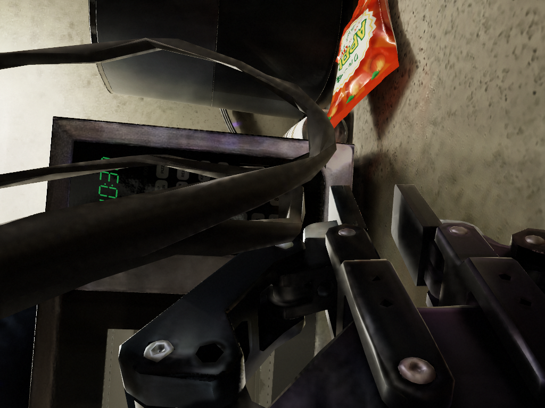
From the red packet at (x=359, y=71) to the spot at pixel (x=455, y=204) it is 0.164 m.
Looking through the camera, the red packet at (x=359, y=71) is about 0.382 m away.
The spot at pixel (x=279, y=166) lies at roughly 0.054 m from the camera.
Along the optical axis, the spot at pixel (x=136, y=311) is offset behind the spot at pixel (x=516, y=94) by 0.141 m.
